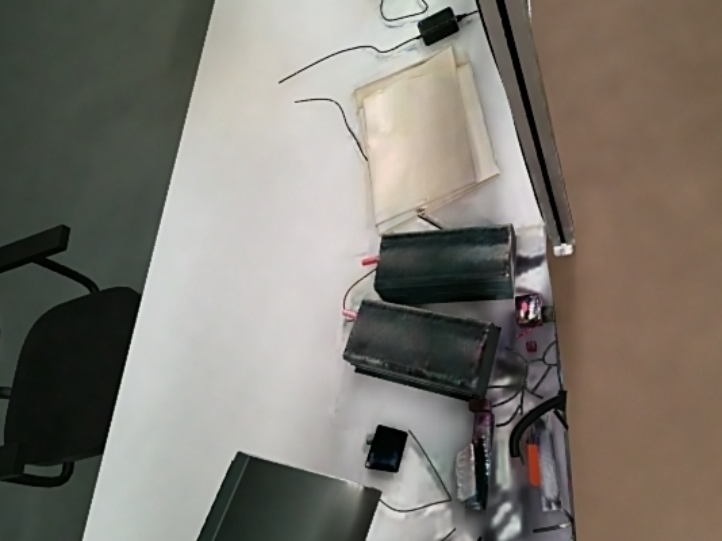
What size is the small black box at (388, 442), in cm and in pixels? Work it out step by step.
Real span ≈ 7.0 cm
Edge pixels: (381, 470), (392, 427)
Span in the image = sqrt((392 - 381)^2 + (470 - 427)^2) = 44 px
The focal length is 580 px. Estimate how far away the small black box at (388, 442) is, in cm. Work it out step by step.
Depth = focal length * real span / span in the image = 580 * 7.0 / 44 = 92.3 cm
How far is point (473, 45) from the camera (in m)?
1.276
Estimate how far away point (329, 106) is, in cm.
136.0
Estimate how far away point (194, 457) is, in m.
1.091
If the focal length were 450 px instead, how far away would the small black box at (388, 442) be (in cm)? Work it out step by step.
Depth = focal length * real span / span in the image = 450 * 7.0 / 44 = 71.6 cm
